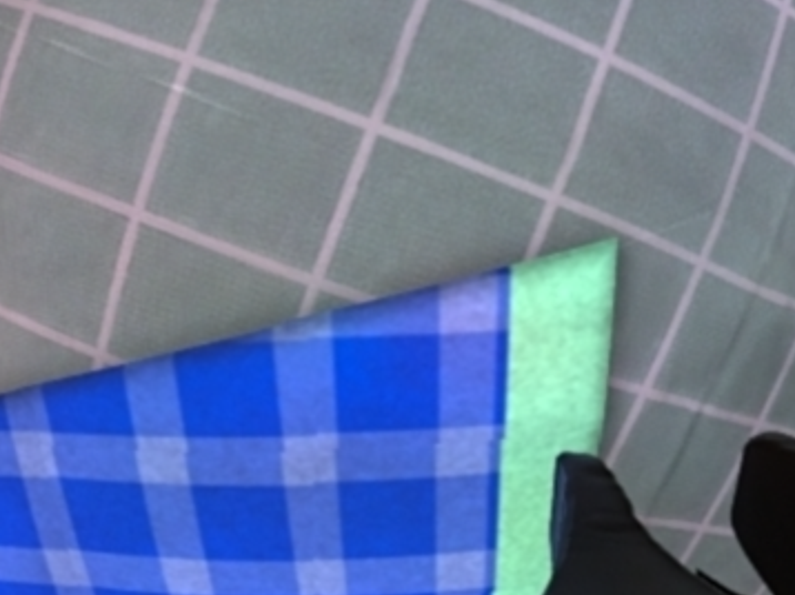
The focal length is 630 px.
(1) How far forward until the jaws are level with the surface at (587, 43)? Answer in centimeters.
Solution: 5.3
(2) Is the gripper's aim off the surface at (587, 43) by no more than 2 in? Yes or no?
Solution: No
